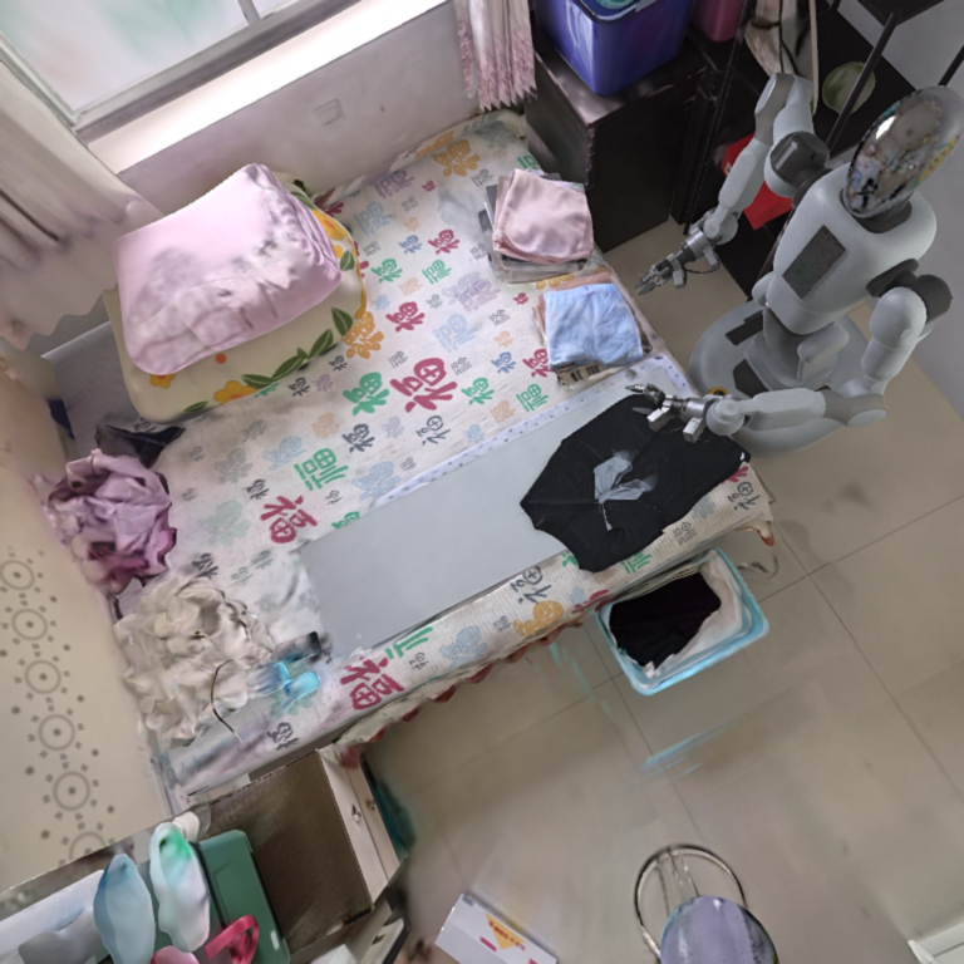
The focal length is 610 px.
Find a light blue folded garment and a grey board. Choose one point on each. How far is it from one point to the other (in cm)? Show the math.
Light blue folded garment: at (580, 333), depth ≈ 199.4 cm
Grey board: at (367, 557), depth ≈ 200.1 cm
Difference across the image ≈ 101.2 cm
Depth difference = 200.1 − 199.4 = 0.7 cm
Distance = √(difference across the image² + depth difference²) = √(101.2² + 0.7²) = 101.2 cm
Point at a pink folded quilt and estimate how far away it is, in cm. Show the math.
Location: (246, 239)
Edges: (123, 325), (314, 217)
Apparent size = √((314 − 123)² + (325 − 217)²) = 219 px
Physical size ≈ 69.2 cm
Distance = focal length × physical size ÷ apparent size = 610 × 69.2 ÷ 219 = 192.7 cm
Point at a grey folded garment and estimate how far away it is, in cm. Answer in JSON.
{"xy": [495, 257], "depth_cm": 219.9}
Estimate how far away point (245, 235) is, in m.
1.907
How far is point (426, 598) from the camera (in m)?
1.941
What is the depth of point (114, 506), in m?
2.029
